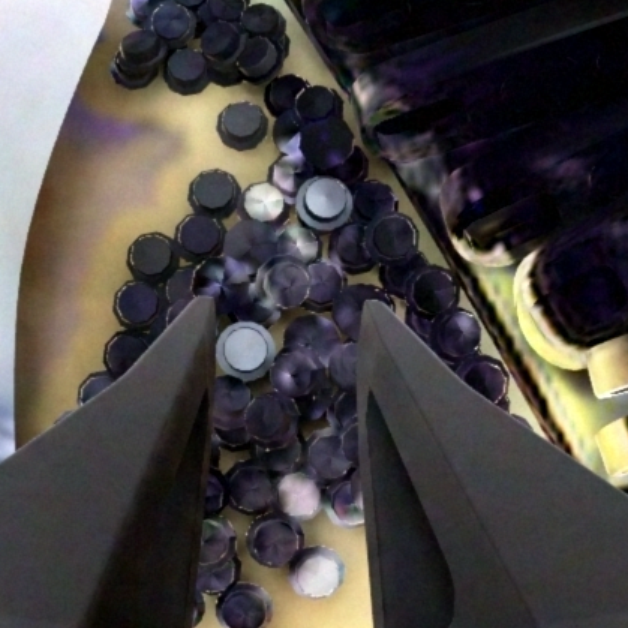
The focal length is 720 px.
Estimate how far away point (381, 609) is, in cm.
9.0
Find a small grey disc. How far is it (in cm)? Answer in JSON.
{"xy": [233, 348], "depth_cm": 15.3}
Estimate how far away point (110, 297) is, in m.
0.165
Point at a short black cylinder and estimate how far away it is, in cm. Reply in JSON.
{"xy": [260, 51], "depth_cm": 17.0}
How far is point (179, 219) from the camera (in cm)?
17.1
